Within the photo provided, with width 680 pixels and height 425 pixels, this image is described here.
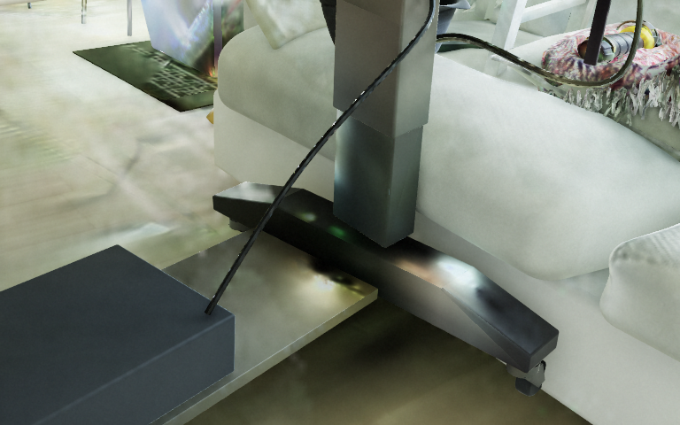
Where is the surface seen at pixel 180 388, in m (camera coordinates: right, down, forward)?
(-0.188, 0.207, 0.894)

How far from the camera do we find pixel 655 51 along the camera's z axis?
1.264 m

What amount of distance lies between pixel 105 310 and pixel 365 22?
50.4 cm

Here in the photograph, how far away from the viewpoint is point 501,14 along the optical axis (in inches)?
53.47

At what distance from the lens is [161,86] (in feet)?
7.844

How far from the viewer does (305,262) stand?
122.1cm

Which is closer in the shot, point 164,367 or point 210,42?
point 164,367

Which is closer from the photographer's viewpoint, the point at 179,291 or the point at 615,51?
the point at 179,291

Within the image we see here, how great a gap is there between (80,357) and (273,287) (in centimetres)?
36.8

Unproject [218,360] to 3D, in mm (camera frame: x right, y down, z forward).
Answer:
(-150, 182, 933)

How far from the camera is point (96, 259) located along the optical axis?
3.331 ft

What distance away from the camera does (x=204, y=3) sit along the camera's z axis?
235.8 centimetres

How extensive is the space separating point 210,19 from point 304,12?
1.004 metres

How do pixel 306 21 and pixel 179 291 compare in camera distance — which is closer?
pixel 179 291

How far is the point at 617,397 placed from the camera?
1.029 metres

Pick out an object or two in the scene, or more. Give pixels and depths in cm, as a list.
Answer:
- red patterned folded cloth (652, 88): 111.0 cm
- dark flat mat (166, 83): 241.7 cm

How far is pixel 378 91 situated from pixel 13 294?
0.540 meters

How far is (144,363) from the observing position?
0.835 metres
